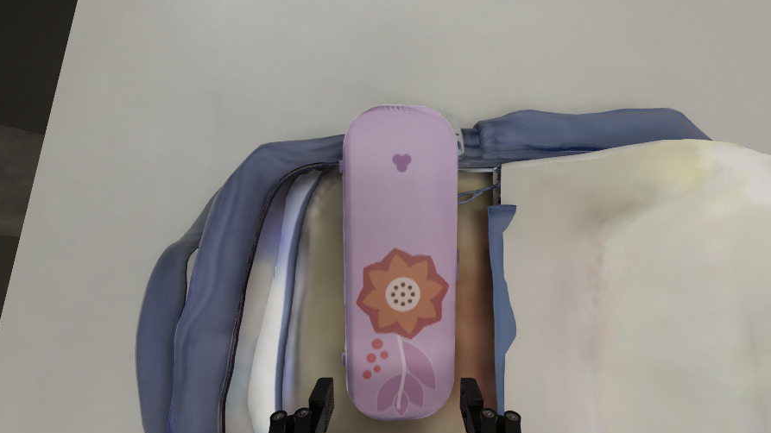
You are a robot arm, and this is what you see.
Does the purple pencil case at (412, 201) lie closer than 6 centimetres to the tips of the claw? Answer: no
Does pixel (341, 373) lie closer than 7 centimetres to the tips of the claw? Answer: no
Does pixel (614, 247) lie closer than 7 centimetres to the tips of the claw? Answer: no
Does pixel (379, 121) lie closer than 8.2 centimetres to the tips of the claw? Answer: no
